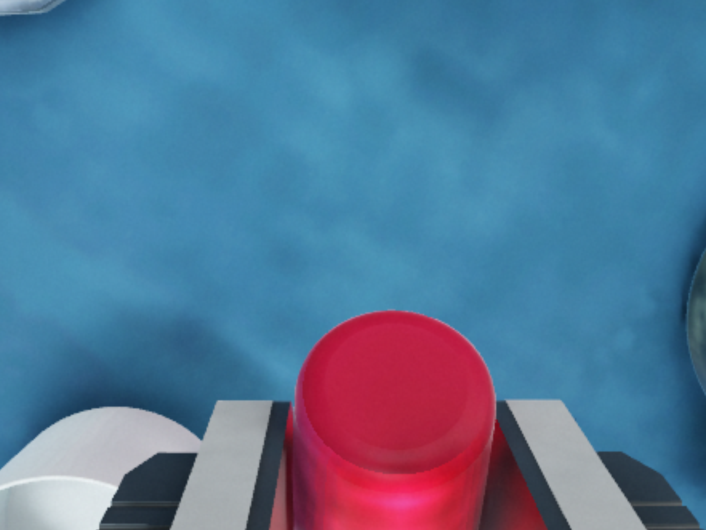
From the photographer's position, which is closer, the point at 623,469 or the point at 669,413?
the point at 623,469

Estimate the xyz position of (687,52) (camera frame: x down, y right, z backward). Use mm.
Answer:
(-41, 65, -213)

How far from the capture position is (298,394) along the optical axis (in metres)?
0.091

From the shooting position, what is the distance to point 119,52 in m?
0.213

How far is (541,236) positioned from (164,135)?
0.078 meters

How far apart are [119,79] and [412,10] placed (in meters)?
0.059

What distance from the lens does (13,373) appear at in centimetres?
22.4

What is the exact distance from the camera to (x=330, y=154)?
0.217m

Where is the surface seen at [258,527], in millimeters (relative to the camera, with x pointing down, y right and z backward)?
(18, -6, -74)

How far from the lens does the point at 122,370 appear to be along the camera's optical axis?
22.4 cm

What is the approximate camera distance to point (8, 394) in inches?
8.85

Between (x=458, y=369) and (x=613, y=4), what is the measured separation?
0.141 meters

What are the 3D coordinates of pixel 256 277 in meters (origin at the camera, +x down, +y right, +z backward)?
(0.003, -0.019, -0.221)

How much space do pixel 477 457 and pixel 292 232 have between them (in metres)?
0.134

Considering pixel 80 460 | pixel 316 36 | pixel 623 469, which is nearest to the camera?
pixel 623 469

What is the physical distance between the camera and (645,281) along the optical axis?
0.725 ft

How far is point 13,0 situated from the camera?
20.2 centimetres

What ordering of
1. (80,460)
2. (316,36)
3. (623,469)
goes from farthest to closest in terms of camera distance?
(316,36), (80,460), (623,469)

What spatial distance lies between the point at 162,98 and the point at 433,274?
6.4 cm

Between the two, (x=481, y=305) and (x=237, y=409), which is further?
(x=481, y=305)

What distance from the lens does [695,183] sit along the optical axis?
0.714 ft

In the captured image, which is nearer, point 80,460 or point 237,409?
point 237,409

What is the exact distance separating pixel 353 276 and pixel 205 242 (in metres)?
0.030
